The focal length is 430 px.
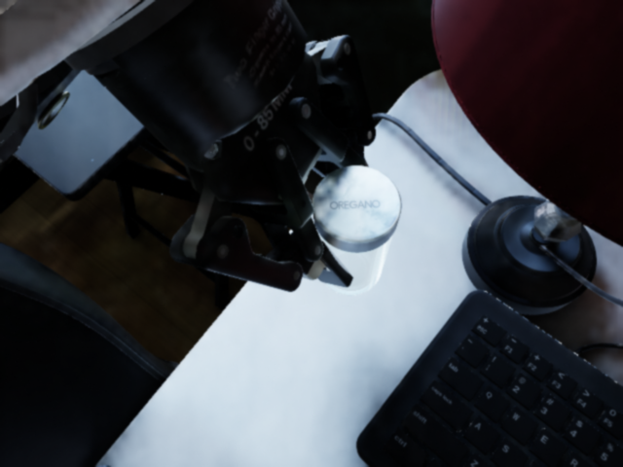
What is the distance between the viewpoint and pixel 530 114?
11.6 centimetres

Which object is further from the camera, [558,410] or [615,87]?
[558,410]

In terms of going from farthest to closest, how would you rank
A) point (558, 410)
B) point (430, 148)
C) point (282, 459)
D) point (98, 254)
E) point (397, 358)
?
1. point (98, 254)
2. point (430, 148)
3. point (397, 358)
4. point (282, 459)
5. point (558, 410)

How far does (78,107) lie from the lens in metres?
0.529

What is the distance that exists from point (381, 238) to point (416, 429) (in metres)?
0.138

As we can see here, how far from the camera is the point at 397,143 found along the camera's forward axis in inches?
15.09

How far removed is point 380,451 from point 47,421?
0.676ft

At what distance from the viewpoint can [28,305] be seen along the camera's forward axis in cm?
24.7

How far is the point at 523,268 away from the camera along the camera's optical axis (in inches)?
11.29

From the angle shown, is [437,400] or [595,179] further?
[437,400]

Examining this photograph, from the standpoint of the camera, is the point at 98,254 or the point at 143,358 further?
the point at 98,254

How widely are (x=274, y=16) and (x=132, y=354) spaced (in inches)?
9.83

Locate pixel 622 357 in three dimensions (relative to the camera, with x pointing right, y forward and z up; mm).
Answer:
(210, 292, -84)

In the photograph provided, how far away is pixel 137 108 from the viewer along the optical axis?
0.151 meters

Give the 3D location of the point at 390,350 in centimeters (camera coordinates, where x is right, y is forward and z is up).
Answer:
(5.7, 30.7, -8.4)

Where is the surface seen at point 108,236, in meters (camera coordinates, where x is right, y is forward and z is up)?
(-0.578, 1.227, -0.010)

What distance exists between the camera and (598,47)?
0.097m

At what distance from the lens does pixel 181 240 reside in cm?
17.7

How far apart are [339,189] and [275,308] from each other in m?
0.143

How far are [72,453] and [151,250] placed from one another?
963 millimetres

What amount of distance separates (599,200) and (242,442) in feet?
0.861

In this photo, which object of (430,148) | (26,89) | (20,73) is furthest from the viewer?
(430,148)

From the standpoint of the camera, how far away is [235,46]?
13.8 centimetres
